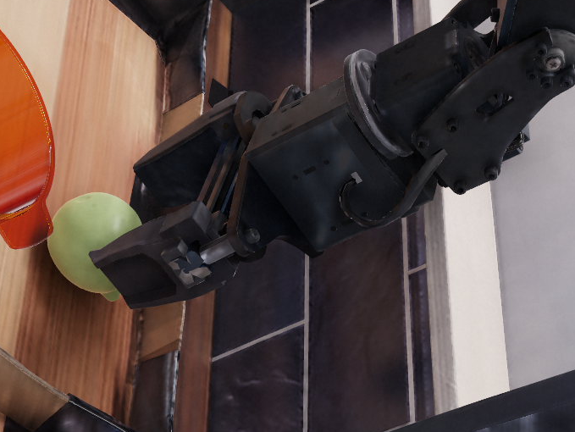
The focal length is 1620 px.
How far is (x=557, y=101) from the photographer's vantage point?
0.625m

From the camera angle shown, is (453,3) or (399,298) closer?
(399,298)

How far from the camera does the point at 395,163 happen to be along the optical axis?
540 millimetres

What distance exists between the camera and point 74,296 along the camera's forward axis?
0.604 m

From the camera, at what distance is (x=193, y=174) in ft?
1.994

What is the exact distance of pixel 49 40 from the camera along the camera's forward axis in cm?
66.0

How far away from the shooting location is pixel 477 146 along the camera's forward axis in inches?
20.80

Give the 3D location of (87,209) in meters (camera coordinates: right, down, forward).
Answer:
(-0.072, -0.002, 0.585)

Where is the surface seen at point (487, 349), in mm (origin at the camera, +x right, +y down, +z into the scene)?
(69, 46, 556)

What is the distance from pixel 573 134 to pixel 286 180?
0.407 ft

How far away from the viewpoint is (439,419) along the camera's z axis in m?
0.513

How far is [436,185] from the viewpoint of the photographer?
1.824 ft

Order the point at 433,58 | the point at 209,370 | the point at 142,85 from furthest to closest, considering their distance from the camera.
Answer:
1. the point at 142,85
2. the point at 209,370
3. the point at 433,58

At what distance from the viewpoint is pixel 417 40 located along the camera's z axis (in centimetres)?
53.6

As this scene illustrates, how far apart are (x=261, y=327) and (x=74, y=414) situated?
137 millimetres

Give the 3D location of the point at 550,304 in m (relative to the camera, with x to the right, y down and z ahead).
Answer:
(0.093, 0.031, 0.570)

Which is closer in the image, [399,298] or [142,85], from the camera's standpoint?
[399,298]

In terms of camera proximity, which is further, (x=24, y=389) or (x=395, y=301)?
(x=395, y=301)

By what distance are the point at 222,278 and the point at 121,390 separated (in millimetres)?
86

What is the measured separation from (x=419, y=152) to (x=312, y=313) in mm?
137

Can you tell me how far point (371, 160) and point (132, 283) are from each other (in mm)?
96

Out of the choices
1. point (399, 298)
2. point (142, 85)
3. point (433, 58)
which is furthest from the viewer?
point (142, 85)

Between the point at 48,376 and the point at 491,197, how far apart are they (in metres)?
0.180
